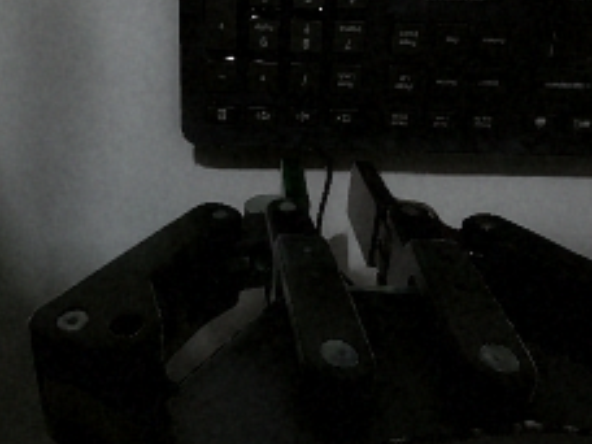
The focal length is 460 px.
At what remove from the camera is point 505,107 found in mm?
224

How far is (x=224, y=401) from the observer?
75 mm

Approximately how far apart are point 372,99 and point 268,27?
2.35 inches

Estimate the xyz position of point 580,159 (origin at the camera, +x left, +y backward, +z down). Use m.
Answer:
(-0.150, -0.265, -0.038)

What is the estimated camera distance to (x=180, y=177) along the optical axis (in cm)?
25.6

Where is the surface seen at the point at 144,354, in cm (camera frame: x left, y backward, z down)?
(2.7, -8.1, 2.1)

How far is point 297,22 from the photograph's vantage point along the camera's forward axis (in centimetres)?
19.8

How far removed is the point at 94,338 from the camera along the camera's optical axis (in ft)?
0.260

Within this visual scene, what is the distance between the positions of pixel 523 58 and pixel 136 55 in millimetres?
186

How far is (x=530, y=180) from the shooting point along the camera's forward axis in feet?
0.883

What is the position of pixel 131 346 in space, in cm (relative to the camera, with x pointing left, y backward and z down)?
(2.8, -7.9, 2.0)

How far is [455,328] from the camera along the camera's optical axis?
0.279ft

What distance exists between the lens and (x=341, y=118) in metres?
0.218

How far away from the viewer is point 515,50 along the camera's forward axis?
21.3 cm
